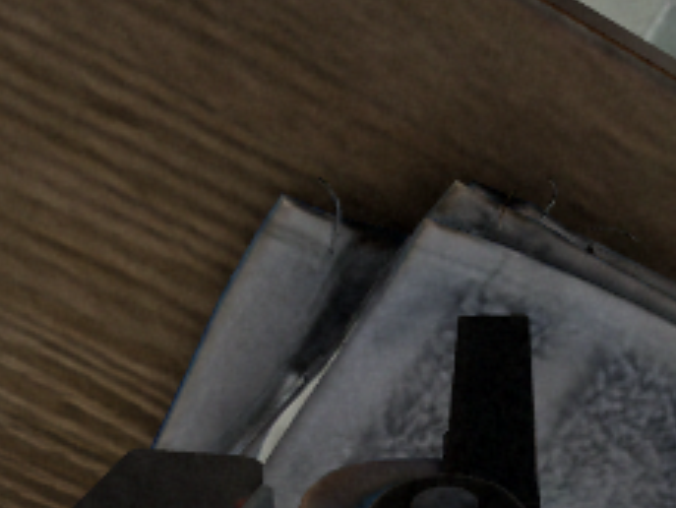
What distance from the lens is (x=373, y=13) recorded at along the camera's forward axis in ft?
0.89

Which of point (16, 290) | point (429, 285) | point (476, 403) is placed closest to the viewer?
point (476, 403)

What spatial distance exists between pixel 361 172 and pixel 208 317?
3.7 cm

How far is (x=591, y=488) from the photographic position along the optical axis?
0.28 metres

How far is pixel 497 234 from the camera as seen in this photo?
0.871 feet

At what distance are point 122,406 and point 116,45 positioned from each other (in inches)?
2.51

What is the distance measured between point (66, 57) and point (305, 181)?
0.04 metres

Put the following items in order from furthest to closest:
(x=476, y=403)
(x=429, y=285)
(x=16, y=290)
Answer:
(x=16, y=290), (x=429, y=285), (x=476, y=403)

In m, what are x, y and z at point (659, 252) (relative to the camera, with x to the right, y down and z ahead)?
(0.054, 0.000, 0.285)

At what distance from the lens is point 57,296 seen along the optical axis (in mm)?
289

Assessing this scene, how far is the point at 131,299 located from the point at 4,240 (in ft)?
0.07

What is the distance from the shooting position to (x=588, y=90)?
27.4cm

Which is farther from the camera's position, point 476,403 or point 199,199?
point 199,199

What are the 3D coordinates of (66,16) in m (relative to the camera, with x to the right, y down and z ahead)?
(-0.042, -0.037, 0.271)

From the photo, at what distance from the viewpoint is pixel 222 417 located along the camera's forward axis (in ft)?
0.96

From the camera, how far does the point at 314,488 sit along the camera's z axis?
0.448ft

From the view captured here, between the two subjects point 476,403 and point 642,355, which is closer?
point 476,403

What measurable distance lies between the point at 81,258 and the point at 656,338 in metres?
0.10

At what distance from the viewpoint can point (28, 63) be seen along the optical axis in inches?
10.78

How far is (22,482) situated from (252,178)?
7.0cm

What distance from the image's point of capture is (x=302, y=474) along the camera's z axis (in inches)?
10.99

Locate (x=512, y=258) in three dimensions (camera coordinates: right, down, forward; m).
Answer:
(0.027, 0.001, 0.264)
